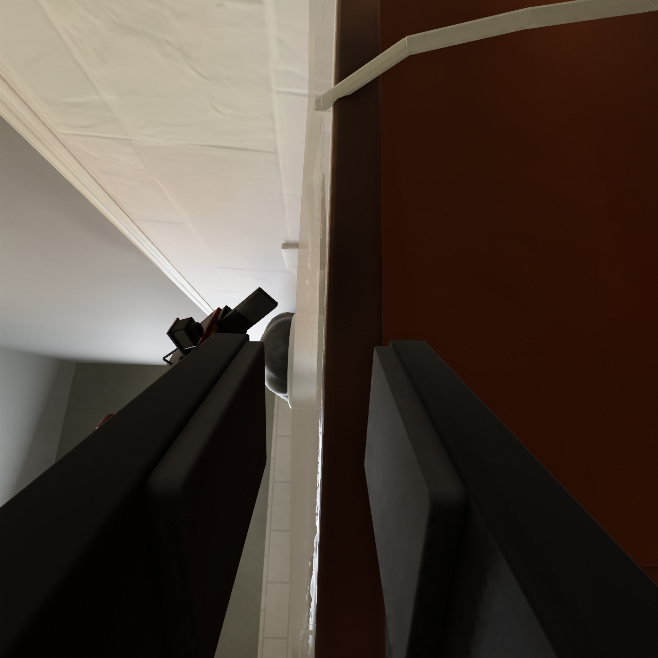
Relative to the jaws, the side-to-side position of the white lamp cord is 73 mm right.
Relative to the jaws, the side-to-side position of the point at <168, 333> is 157 mm left.
Relative to the jaws, the side-to-side position of the point at <604, 2> is 78 mm right.
Relative to the jaws, the side-to-side position of the point at <216, 315> is 134 mm left.
In end-effector coordinates, the vertical delta from the gripper's pointing axis to the white lamp cord is 91 mm up.
The vertical component of the point at <604, 2>'s offset from the gripper axis, in the wrist image, is 93 mm up.
Measured from the camera, the white lamp cord is 93 mm away.
